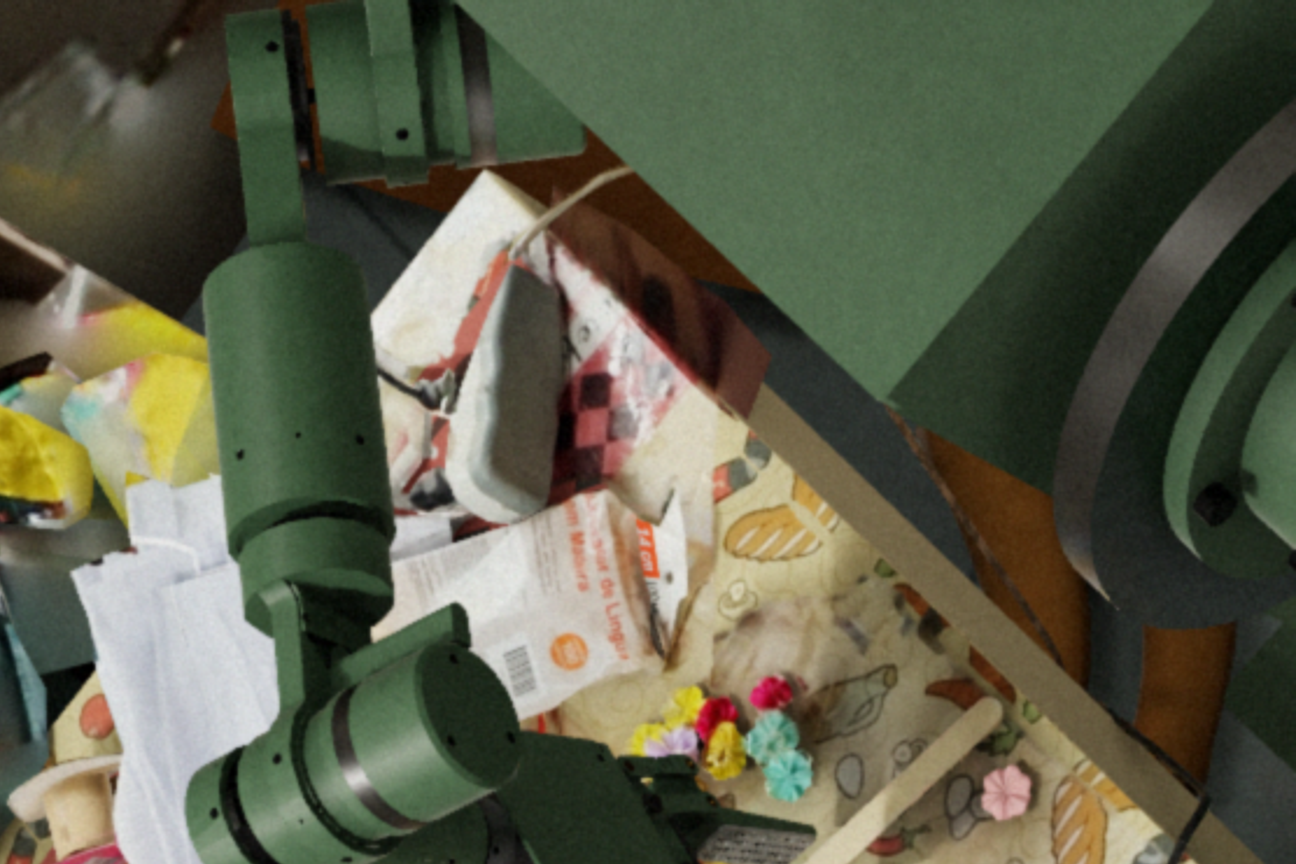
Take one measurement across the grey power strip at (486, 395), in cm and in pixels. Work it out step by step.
Physical size ≈ 11.1 cm
Edge pixels: (471, 512), (501, 281)
Size in pixels = √((501 - 471)² + (512 - 281)²) = 233 px
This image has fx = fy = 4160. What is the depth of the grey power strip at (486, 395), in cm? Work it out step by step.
Distance = focal length · physical size / size in pixels = 4160 · 11.1 / 233 = 198.2 cm
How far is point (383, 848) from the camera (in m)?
1.478
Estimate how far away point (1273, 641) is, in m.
2.237
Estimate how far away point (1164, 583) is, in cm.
110.3
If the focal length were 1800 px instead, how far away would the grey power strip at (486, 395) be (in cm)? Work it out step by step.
Distance = focal length · physical size / size in pixels = 1800 · 11.1 / 233 = 85.8 cm
